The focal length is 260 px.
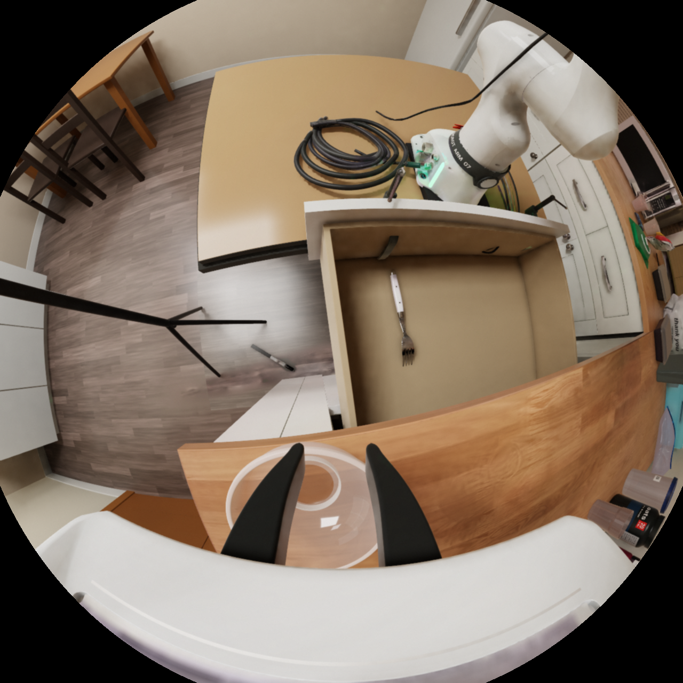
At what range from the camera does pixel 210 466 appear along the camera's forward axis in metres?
0.265

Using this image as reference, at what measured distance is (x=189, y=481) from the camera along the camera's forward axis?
26.0 cm

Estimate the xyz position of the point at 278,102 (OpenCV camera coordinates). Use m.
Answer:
(-0.161, -0.609, 0.433)

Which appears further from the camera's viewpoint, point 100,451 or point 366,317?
point 100,451

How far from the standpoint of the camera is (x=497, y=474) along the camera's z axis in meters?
0.306

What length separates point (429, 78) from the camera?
1.556ft

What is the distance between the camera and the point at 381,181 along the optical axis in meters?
0.431

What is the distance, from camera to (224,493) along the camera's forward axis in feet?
0.869

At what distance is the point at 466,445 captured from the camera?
11.86 inches

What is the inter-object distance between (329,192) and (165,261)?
1.148 meters

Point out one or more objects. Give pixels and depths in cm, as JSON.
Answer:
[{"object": "fork", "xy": [399, 307], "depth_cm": 50.0}]

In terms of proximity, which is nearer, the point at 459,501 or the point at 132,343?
the point at 459,501

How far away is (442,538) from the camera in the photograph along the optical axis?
0.294 m

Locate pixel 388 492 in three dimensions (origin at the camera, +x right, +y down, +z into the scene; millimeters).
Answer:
(21, 68, 100)

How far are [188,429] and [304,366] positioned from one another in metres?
0.702

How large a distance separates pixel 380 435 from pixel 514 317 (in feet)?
1.647

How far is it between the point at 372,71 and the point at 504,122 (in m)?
0.557

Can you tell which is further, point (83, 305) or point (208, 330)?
point (208, 330)
